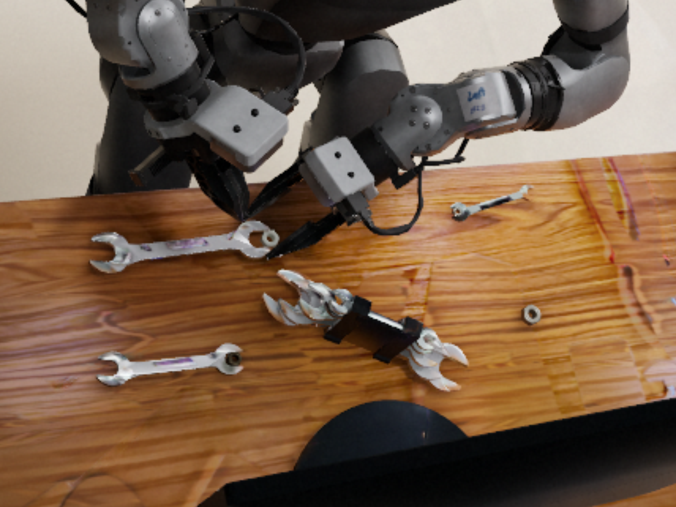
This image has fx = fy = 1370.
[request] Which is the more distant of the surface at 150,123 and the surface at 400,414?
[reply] The surface at 400,414
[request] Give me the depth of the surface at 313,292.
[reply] 121.9 cm
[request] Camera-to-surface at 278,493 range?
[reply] 80.5 cm
